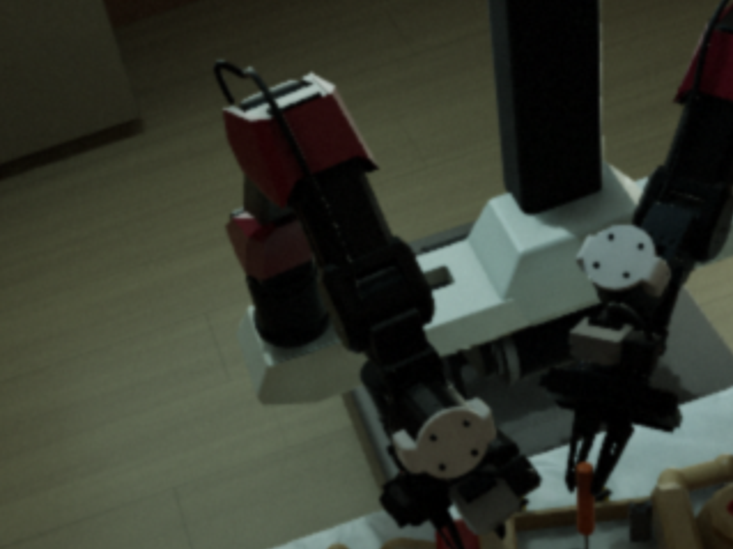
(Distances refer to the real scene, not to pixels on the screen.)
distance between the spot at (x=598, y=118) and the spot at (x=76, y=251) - 1.46m
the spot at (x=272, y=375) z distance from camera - 1.46m
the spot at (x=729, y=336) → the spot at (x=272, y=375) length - 1.04m
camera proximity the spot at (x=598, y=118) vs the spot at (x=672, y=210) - the spot at (x=672, y=210)
